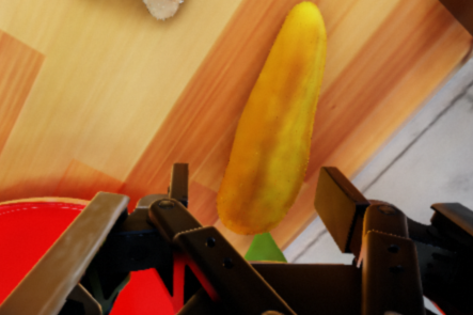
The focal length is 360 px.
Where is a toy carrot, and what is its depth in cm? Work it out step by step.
Location: (270, 112)
Edge pixels: (239, 122), (311, 138)
Size in pixels = sqrt((311 - 239)**2 + (138 - 122)**2) = 74 px
Actual size ~ 3.3 cm
Depth = focal length * actual size / size in pixels = 360 * 3.3 / 74 = 16.1 cm
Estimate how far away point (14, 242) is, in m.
0.198
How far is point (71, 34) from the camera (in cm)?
15.2
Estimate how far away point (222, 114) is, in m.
0.177
